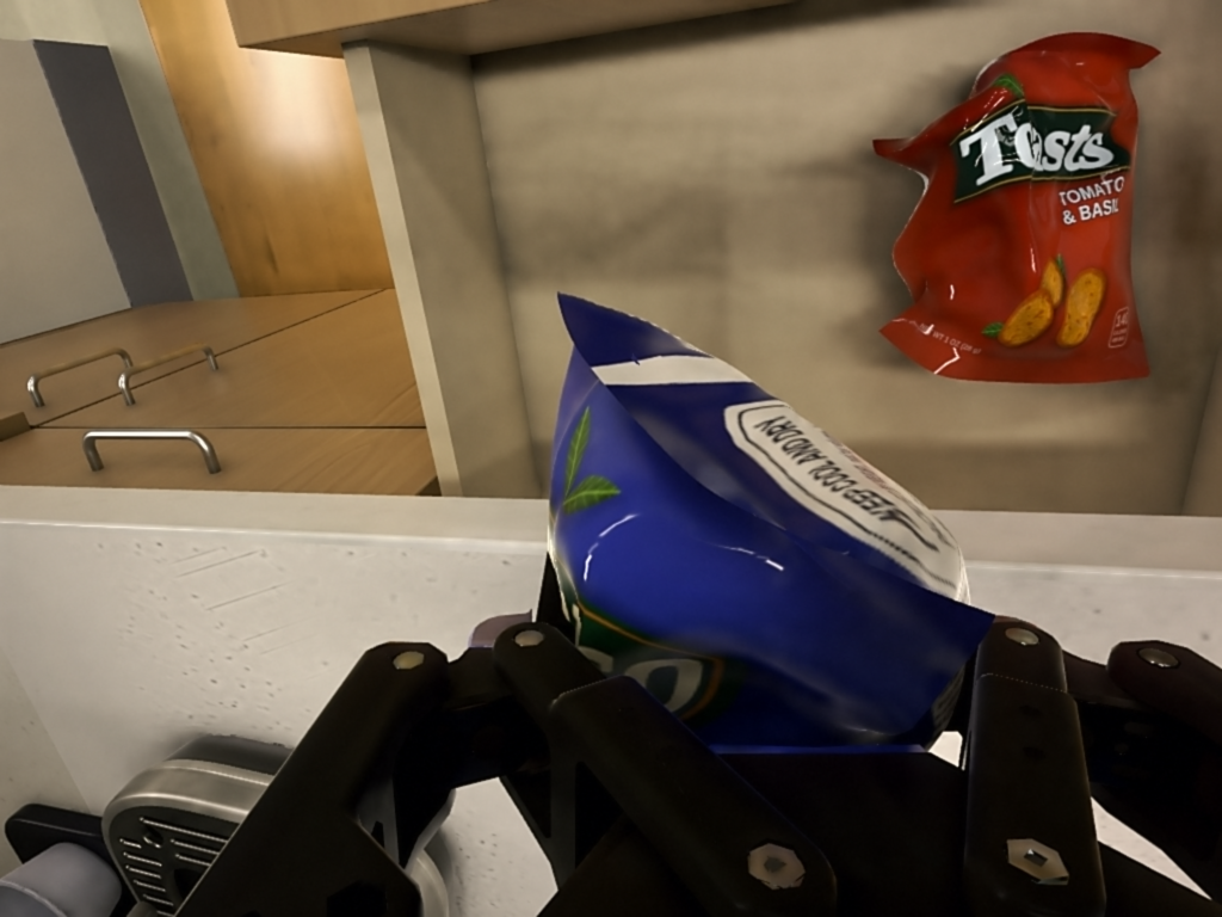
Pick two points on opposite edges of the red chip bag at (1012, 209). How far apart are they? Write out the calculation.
True size ≈ 13.4 cm
Edge pixels: (1007, 381), (1018, 47)
Size in pixels = √((1018 - 1007)² + (381 - 47)²) = 334 px
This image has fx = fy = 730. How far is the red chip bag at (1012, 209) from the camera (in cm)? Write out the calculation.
Depth = focal length · true size / size in pixels = 730 · 13.4 / 334 = 29.3 cm
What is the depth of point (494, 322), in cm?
40.4
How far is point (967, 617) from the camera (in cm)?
8.6
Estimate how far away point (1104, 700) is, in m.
0.11
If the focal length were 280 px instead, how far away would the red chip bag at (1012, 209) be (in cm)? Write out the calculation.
Depth = focal length · true size / size in pixels = 280 · 13.4 / 334 = 11.2 cm
